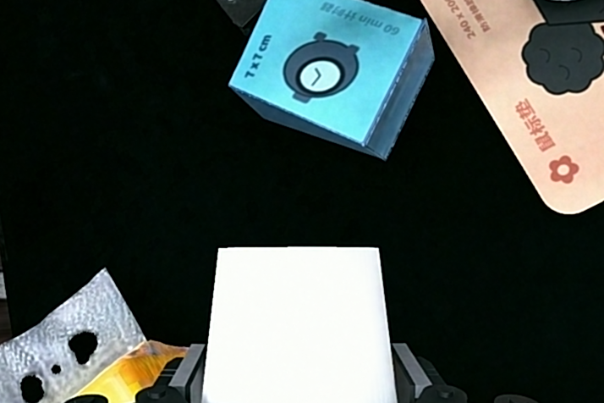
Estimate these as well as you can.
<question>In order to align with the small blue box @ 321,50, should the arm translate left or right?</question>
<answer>right</answer>
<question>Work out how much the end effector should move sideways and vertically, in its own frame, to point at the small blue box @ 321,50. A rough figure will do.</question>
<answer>right 2 cm, up 13 cm</answer>
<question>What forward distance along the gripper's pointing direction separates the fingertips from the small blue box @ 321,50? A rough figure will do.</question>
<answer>12 cm</answer>
